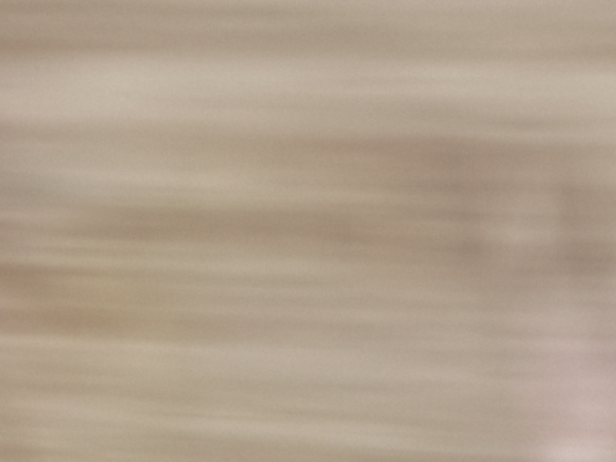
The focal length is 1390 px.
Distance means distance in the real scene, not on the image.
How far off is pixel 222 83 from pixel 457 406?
0.230 ft

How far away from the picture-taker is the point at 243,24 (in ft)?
0.65

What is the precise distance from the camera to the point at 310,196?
21.4 centimetres

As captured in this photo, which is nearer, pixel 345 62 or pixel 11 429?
pixel 345 62

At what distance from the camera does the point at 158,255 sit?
22.5cm

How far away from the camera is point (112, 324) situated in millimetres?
235

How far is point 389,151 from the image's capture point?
207 millimetres

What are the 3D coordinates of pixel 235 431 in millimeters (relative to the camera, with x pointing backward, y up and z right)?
(-245, -35, -13)

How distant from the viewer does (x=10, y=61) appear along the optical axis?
207 mm

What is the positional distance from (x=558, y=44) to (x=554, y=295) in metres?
0.04

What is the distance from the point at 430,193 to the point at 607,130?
28 millimetres

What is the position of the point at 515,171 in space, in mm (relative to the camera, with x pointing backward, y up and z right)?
(-205, 9, 31)

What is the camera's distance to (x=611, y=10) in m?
0.19

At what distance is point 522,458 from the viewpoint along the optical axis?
0.783 ft

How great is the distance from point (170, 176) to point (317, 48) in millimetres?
33

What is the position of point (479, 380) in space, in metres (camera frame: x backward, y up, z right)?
(-0.230, -0.025, 0.028)

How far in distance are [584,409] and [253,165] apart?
69 mm

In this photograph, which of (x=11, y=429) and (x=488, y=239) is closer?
(x=488, y=239)

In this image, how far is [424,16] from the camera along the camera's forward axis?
0.633 ft

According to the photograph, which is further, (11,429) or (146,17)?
(11,429)
